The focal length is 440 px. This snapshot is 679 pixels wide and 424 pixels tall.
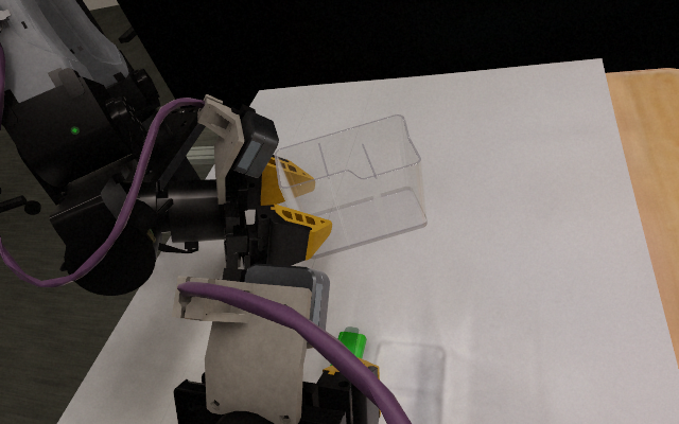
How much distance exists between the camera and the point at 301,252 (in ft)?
1.304

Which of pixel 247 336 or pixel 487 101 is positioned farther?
pixel 487 101

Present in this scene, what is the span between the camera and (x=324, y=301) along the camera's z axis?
23.6 cm

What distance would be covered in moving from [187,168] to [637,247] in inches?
23.93

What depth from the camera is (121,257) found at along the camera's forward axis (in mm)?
305

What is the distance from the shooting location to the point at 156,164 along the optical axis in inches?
25.19

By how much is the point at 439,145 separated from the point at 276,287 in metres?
0.366

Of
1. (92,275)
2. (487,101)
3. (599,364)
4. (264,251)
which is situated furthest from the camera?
(487,101)

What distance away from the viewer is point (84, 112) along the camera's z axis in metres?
0.334

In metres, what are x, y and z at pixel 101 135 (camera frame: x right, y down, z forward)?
(-0.183, -0.059, 0.341)

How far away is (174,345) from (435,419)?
0.255 meters

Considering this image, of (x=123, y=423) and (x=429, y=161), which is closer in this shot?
(x=123, y=423)

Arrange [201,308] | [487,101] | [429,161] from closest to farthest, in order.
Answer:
[201,308], [429,161], [487,101]

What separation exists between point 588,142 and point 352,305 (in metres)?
0.310

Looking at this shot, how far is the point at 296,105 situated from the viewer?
67.6 centimetres

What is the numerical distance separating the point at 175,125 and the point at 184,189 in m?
0.362

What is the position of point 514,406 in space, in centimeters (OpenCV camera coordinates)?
(12.6, 14.1, 32.0)

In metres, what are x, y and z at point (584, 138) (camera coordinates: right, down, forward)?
(0.267, -0.080, 0.482)

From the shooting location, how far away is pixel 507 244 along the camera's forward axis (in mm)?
415

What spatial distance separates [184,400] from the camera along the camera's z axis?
24.9 cm

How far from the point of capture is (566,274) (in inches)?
14.96

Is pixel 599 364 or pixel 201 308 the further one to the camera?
pixel 599 364

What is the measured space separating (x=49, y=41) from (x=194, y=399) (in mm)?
278
